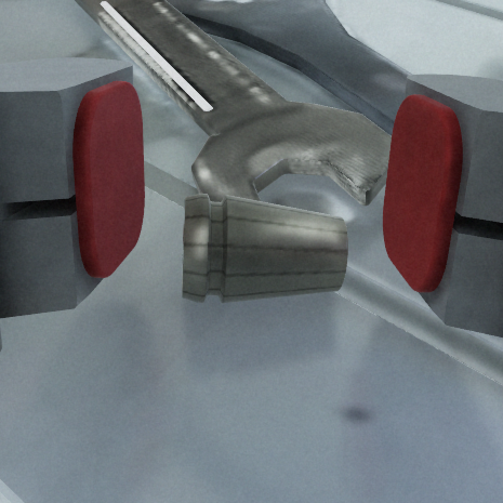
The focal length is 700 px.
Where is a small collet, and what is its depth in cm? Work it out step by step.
Pixel: (247, 237)
Opposite edges: (182, 247), (348, 254)
Apparent span = √((348 - 182)² + (254 - 247)²) = 166 px
Physical span ≈ 3.4 cm
Distance from the camera = focal length · physical span / apparent span = 700 · 3.4 / 166 = 14.3 cm
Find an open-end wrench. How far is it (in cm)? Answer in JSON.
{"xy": [358, 153], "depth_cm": 17.8}
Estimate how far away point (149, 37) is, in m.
0.23
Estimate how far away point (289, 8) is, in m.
0.27
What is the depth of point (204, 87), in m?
0.21
